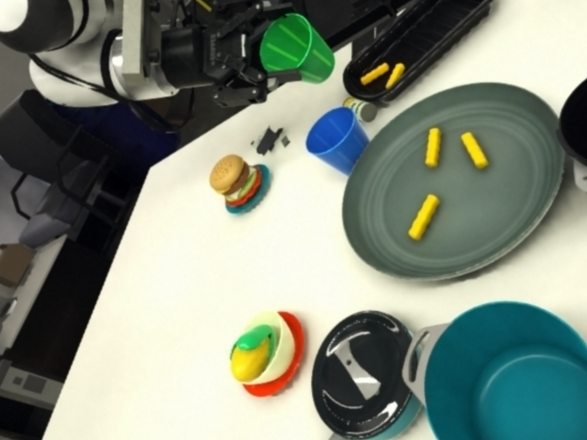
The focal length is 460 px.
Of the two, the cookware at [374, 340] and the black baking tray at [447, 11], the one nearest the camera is the cookware.
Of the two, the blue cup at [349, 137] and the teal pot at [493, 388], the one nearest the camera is the teal pot.
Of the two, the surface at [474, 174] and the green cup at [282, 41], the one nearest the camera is the surface at [474, 174].
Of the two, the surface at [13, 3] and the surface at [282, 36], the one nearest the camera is the surface at [13, 3].
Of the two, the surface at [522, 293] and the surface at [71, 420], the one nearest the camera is the surface at [522, 293].
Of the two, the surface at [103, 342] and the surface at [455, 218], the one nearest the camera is the surface at [455, 218].
